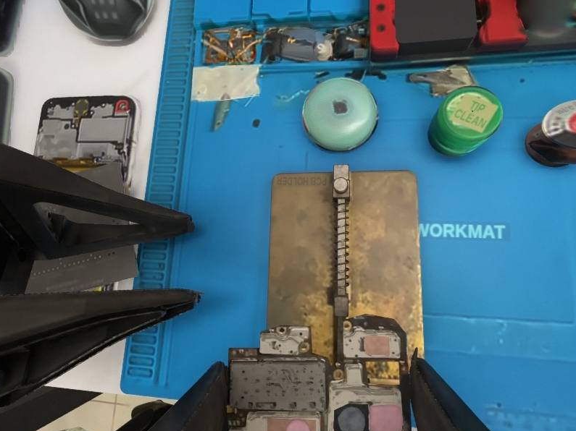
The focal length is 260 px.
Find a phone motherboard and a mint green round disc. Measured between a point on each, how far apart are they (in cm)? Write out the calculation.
Phone motherboard: pixel (331, 412), depth ~ 8.9 cm
Mint green round disc: pixel (342, 108), depth ~ 15.0 cm
Offset across the image ~ 13.1 cm
Depth offset = 15.0 - 8.9 = 6.1 cm
Distance = sqrt(offset across the image**2 + depth offset**2) = sqrt(13.1**2 + 6.1**2) = 14.5 cm
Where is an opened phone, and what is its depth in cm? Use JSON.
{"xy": [114, 118], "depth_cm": 17.8}
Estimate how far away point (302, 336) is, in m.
0.09
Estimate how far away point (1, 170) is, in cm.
9.5
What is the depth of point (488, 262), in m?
0.14
